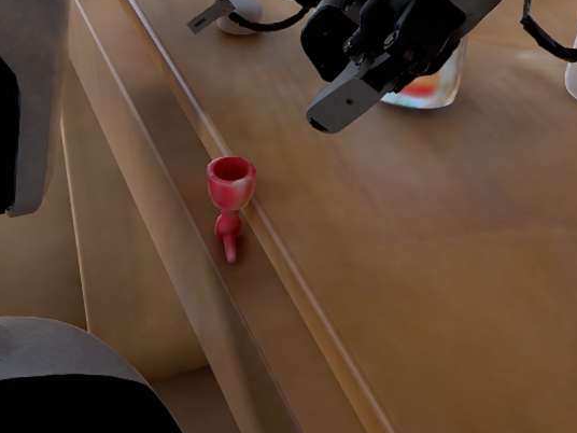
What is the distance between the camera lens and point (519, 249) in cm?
49.3

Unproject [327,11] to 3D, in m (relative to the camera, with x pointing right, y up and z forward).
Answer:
(0.022, 0.113, 0.474)

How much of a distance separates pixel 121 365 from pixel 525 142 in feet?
1.878

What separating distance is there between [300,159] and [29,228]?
66.0cm

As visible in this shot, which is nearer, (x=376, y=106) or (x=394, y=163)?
(x=394, y=163)

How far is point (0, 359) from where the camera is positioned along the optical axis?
0.929m

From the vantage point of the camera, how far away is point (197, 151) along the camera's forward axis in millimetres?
601

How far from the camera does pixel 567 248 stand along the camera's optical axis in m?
0.495

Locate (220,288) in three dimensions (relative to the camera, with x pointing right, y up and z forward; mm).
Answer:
(-40, -42, 510)

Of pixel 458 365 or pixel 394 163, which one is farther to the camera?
pixel 394 163

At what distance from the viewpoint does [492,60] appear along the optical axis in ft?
2.158

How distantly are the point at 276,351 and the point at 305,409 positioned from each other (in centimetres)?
4.1

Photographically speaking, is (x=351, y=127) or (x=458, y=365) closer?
(x=458, y=365)

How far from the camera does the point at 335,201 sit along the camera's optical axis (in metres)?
0.522

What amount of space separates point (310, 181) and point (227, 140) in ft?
0.223

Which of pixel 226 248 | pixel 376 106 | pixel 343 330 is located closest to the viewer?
pixel 343 330

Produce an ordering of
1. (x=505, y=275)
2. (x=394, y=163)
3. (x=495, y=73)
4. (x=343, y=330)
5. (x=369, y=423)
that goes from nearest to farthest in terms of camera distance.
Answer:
(x=369, y=423) → (x=343, y=330) → (x=505, y=275) → (x=394, y=163) → (x=495, y=73)

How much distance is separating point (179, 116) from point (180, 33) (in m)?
0.081

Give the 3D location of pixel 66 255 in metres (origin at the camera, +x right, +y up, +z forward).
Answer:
(-0.297, -0.052, 1.168)

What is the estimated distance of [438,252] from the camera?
489 millimetres

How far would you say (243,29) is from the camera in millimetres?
671

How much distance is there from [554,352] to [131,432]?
66.4 centimetres

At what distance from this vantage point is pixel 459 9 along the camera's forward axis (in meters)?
0.409
